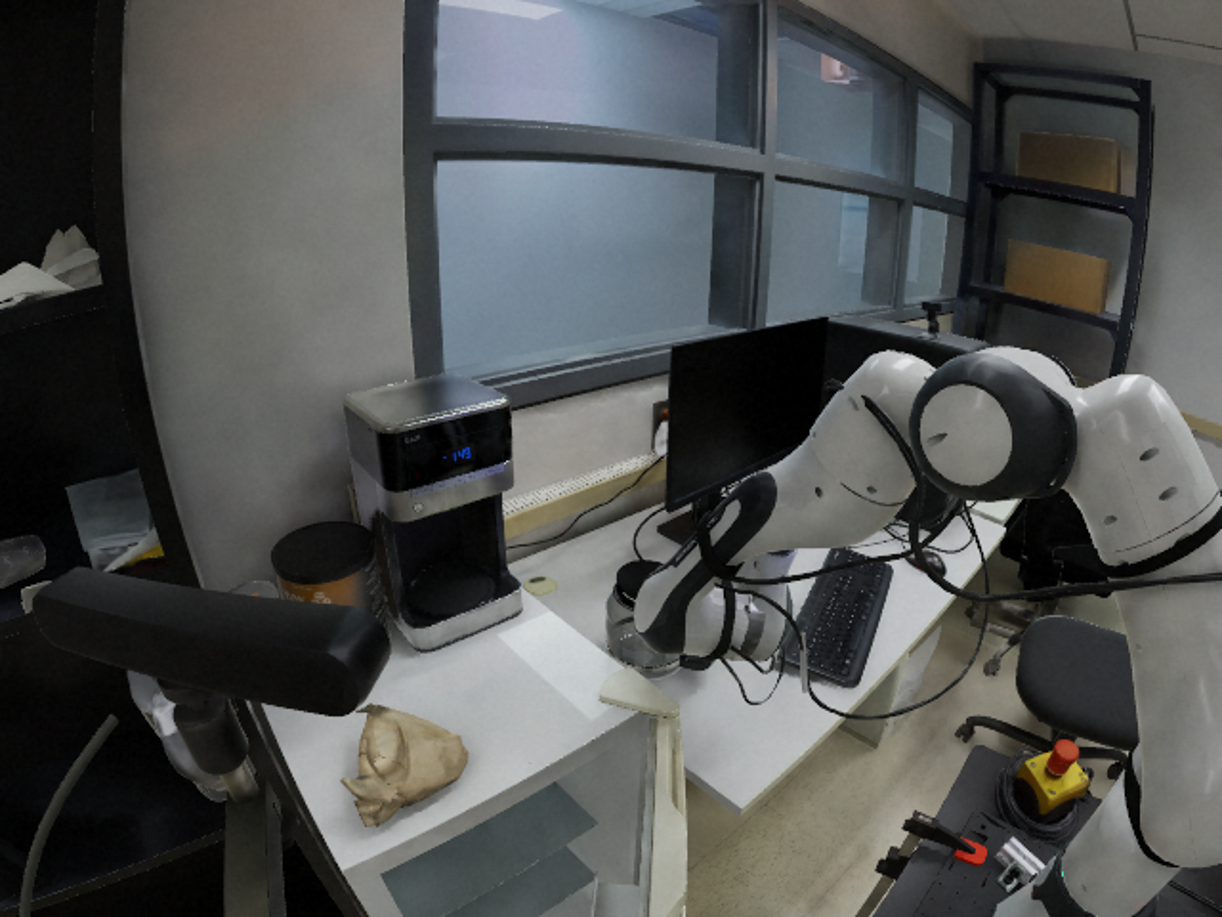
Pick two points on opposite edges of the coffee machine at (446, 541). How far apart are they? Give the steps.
Real span: about 39.9 cm
Edges: (423, 378), (460, 639)
Span in pixels = sqrt((460 - 423)^2 + (639 - 378)^2) = 264 px
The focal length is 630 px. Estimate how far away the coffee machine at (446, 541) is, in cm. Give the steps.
Distance from the camera = focal length * real span / span in pixels = 630 * 39.9 / 264 = 95.2 cm
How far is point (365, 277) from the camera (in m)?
0.883
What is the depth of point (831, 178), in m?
1.769
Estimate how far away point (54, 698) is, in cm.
66.6
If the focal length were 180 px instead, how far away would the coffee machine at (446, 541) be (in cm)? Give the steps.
Distance from the camera = focal length * real span / span in pixels = 180 * 39.9 / 264 = 27.2 cm
